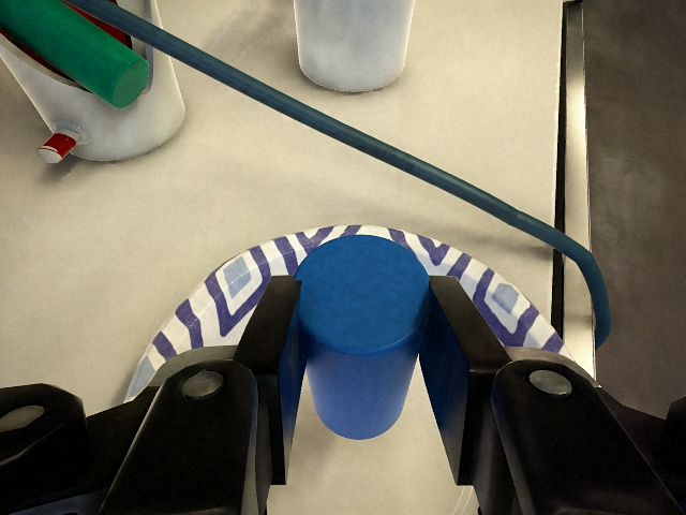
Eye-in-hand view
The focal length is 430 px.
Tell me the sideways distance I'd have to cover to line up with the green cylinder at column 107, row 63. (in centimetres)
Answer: Should be 11.3 cm left.
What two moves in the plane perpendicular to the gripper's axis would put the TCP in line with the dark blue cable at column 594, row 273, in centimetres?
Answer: It's 12.2 cm right and 3.3 cm down in the gripper's frame.
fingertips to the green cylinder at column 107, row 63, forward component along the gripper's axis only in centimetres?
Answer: I'd say 13.0 cm.
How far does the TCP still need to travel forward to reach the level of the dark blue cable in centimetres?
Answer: Close to 11.3 cm.
